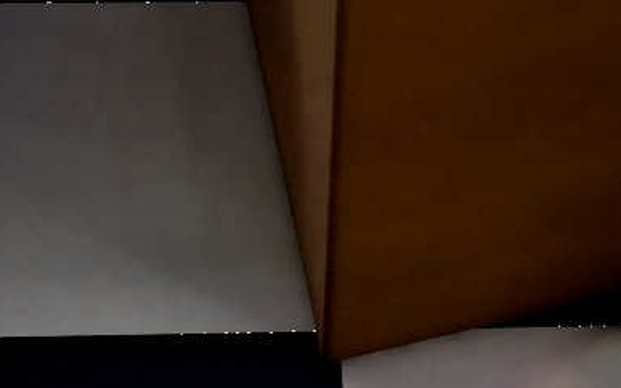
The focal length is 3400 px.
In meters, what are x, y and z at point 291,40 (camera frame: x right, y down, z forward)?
(-0.013, -0.105, 2.339)

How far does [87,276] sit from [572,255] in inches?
13.49

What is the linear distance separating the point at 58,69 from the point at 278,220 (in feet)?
0.69

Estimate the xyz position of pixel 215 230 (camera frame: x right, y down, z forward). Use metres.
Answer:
(-0.068, 0.026, 2.441)

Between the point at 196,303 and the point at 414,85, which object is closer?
the point at 414,85

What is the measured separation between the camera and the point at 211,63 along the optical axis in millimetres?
2537

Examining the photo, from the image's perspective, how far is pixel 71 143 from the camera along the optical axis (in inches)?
97.72

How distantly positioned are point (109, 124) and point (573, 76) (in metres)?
0.43

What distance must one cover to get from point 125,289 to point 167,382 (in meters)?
0.09

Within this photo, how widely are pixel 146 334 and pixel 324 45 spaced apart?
1.005 ft

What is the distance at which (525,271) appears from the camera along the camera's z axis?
2363 mm

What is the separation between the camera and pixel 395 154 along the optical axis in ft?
7.28

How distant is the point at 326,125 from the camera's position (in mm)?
2214

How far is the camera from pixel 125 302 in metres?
2.40

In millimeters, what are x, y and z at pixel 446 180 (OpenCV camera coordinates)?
(90, -9, 2251)

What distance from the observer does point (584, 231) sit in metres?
2.35

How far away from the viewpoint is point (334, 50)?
213.7 centimetres

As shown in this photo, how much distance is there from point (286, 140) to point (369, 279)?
0.533ft

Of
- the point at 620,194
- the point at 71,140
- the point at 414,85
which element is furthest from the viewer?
the point at 71,140

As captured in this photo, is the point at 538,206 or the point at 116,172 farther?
the point at 116,172

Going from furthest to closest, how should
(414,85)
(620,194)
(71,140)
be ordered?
(71,140)
(620,194)
(414,85)

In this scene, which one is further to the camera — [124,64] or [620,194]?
[124,64]

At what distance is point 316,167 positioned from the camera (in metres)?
2.28
